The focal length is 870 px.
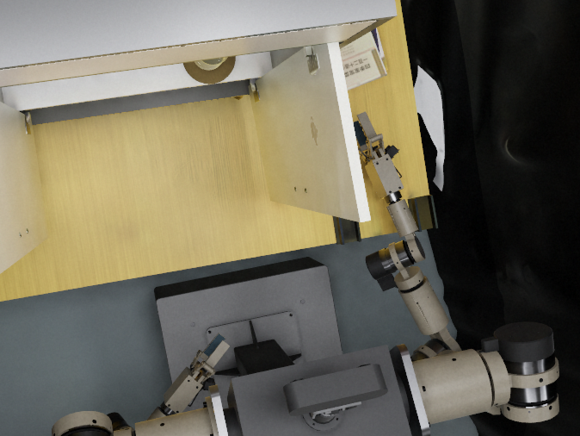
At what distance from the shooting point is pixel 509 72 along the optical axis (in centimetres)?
228.4

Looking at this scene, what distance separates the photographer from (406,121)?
2.027 m

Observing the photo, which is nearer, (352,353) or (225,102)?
(352,353)

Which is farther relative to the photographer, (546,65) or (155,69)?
(546,65)

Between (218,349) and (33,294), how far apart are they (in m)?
0.429

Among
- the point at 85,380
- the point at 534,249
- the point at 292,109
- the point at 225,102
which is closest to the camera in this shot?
the point at 292,109

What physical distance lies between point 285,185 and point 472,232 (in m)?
1.095

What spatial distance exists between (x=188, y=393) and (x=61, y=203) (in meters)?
0.497

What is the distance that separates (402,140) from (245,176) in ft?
1.233

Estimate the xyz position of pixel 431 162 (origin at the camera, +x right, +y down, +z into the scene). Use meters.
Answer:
(0.441, -0.173, 2.723)

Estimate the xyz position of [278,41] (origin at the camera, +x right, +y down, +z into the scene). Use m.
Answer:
(-0.013, -0.203, 1.008)

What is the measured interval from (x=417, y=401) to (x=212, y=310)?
99.7 centimetres

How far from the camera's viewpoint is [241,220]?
77.62 inches

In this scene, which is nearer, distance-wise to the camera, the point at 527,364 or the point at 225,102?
the point at 527,364

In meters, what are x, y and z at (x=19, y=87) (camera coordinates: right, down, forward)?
(-0.489, -0.235, 1.567)

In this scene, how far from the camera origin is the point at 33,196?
63.56 inches

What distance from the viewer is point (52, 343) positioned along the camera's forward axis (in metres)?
2.646

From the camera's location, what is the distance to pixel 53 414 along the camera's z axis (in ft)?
8.720

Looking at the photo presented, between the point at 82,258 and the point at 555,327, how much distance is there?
1193mm

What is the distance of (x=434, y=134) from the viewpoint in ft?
8.735

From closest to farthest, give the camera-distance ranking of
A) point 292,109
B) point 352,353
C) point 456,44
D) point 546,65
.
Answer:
point 292,109
point 352,353
point 546,65
point 456,44

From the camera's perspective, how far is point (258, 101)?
1.730m

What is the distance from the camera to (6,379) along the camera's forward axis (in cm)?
262.7
